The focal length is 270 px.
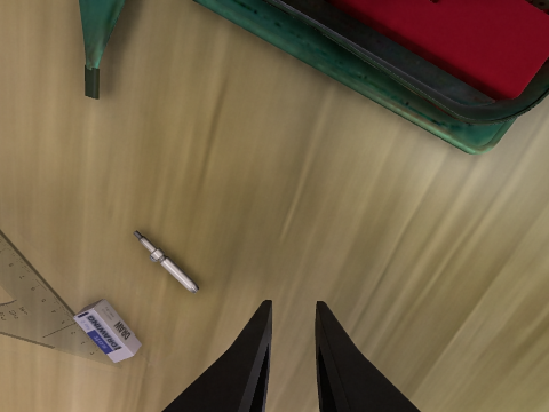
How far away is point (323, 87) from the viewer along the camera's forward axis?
12.7cm

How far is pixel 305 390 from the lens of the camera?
194mm

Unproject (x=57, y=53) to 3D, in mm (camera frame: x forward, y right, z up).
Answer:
(139, -105, 75)

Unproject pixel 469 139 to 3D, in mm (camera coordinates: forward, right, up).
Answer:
(122, 93, 32)

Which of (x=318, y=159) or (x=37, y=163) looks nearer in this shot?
(x=318, y=159)

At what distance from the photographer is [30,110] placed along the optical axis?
15.1 cm

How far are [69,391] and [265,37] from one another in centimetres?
29.2

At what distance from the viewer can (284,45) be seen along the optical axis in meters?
0.119

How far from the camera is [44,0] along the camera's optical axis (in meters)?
0.132

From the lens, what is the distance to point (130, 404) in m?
0.221

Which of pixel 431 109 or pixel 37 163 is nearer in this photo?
pixel 431 109

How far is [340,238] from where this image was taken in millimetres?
152

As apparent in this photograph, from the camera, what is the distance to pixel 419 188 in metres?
0.137

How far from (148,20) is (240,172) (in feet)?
0.265

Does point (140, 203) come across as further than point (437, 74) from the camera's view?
Yes

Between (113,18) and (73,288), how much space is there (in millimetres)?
165

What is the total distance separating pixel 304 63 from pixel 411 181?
7.9 centimetres
